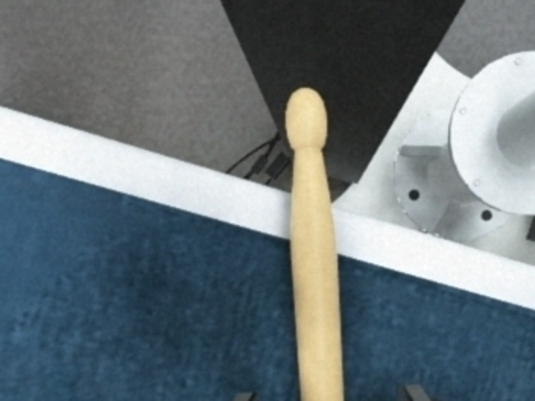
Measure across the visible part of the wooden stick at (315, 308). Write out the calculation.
Actual size ≈ 1.6 cm
Opposite edges: (294, 310), (338, 307)
Apparent size = √((338 - 294)² + (310 - 307)²) = 44 px
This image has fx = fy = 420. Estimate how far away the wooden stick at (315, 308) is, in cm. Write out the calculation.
Depth = focal length × actual size / apparent size = 420 × 1.6 / 44 = 15.3 cm
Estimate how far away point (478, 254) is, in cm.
16.8
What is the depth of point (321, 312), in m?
0.147
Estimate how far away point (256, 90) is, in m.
0.864
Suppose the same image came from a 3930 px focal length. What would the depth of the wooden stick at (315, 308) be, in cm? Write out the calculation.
Depth = focal length × actual size / apparent size = 3930 × 1.6 / 44 = 142.9 cm
